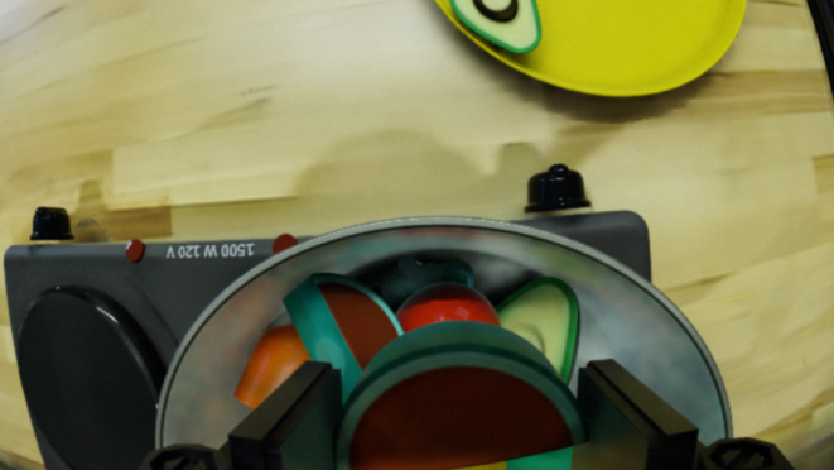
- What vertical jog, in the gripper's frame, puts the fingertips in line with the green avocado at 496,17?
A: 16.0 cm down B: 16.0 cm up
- B
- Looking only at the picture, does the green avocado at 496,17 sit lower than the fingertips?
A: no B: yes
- A
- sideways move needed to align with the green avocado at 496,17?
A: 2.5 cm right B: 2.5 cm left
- A
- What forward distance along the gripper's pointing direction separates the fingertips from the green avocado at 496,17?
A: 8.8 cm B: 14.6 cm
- B
